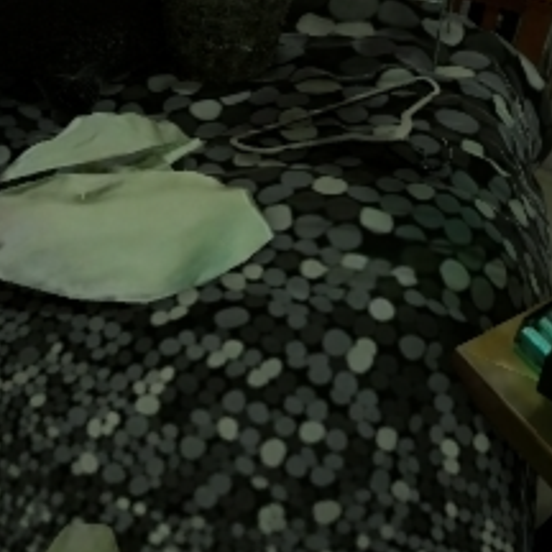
distance camera point (300, 152)
Report lengths in m.
~0.773 meters

Identify whichever of the wicker basket near (259, 24) and the white cloth near (129, 254) lies farther from the camera.
The wicker basket

In the actual world, the wicker basket near (259, 24) is how far from the white hanger near (405, 123) (m)?
~0.297 meters

In three-dimensional space, how far apart are the white cloth near (129, 254) and the dark speckled pillow near (100, 37) (m)?
~0.516 meters

What's the range from the camera to the dark speckled pillow near (100, 37) (m)?
~0.872 meters

